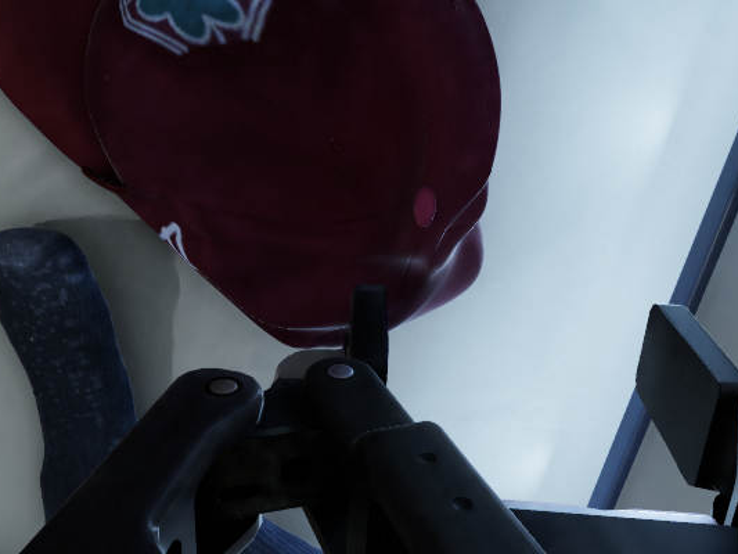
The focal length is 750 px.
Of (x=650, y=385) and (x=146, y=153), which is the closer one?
(x=650, y=385)

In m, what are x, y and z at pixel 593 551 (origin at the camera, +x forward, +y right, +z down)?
(0.088, 0.026, 0.032)

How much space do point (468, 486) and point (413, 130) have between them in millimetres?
198

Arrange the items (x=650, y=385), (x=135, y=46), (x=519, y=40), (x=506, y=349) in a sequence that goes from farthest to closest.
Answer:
(x=506, y=349)
(x=519, y=40)
(x=135, y=46)
(x=650, y=385)

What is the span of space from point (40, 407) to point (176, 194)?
0.460ft

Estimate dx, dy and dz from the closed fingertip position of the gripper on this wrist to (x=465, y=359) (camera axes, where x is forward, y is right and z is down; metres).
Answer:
(0.259, 0.024, 0.037)

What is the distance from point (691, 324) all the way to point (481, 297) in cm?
26.5

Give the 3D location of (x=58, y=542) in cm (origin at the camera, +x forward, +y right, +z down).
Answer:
(8.2, -3.4, 2.9)

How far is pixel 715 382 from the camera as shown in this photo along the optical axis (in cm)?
12.8

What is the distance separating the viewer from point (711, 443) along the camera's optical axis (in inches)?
5.12

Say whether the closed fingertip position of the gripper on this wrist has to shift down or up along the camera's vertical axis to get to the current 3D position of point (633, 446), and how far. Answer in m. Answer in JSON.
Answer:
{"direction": "down", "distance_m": 0.081}

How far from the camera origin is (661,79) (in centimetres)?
38.5

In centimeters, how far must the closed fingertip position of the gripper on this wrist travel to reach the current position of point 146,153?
21.5

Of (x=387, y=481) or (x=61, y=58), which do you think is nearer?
(x=387, y=481)

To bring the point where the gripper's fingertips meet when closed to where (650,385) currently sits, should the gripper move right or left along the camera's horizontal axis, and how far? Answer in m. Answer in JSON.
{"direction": "right", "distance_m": 0.028}

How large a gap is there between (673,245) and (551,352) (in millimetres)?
91

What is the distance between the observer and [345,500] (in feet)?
0.404

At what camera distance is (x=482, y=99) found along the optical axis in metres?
0.257

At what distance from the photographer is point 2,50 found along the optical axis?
0.315 metres

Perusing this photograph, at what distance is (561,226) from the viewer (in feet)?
1.335

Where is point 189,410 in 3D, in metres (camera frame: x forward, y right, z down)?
(0.107, -0.026, 0.019)

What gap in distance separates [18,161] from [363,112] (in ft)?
0.547

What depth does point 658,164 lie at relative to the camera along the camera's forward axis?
0.404 metres

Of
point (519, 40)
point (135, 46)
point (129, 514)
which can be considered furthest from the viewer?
point (519, 40)

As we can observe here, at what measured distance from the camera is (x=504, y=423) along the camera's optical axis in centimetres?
45.1

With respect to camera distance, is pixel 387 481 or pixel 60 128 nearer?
pixel 387 481

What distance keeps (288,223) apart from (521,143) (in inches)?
5.35
